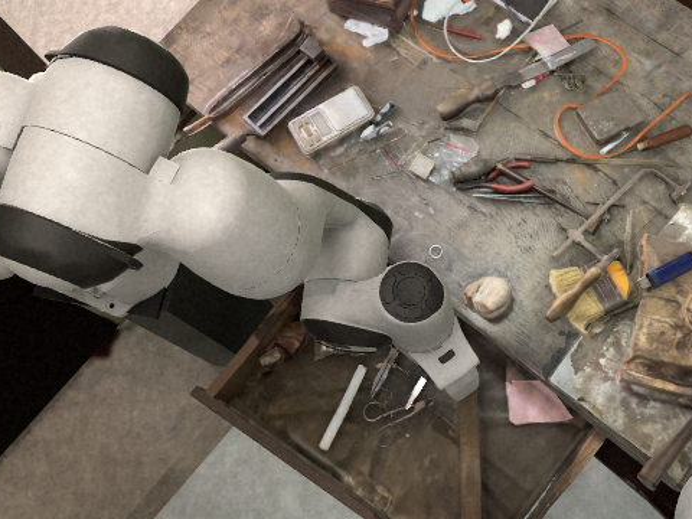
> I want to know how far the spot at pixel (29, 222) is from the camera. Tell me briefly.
Maybe 627 mm.
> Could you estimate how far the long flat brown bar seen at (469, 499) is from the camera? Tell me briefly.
Approximately 1179 mm.
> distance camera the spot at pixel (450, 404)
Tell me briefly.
Around 1263 mm.
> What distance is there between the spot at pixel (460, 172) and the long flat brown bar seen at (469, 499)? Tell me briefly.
Estimated: 473 mm.
